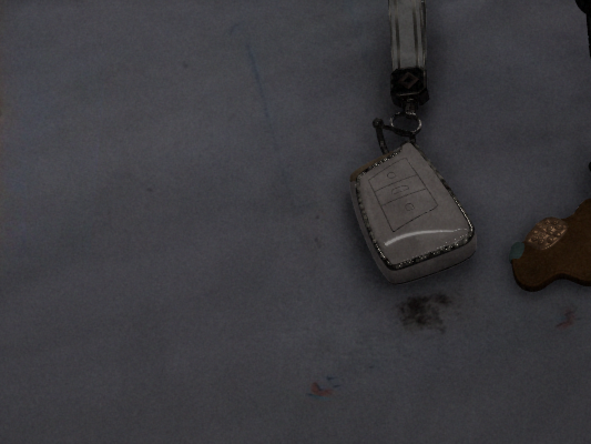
Estimate how far from the lens the surface at (521, 430) is. A rough figure will do.

19 inches

Estimate how far from the lens the white car key fob at pixel (432, 221) is. A rough figure will do.

22 inches

Estimate how far from the lens the surface at (172, 226) is. A rough figure will do.

24 inches

Estimate how far from the lens the surface at (263, 440) is. A rough figure will do.

20 inches

Estimate how far from the lens the surface at (427, 391) is. A rough figure will do.

20 inches

Estimate how far from the lens the surface at (478, 322) is. A rough figure will do.

21 inches

Along the viewing direction, how far away is the surface at (108, 145)? A rough figure will do.

26 inches

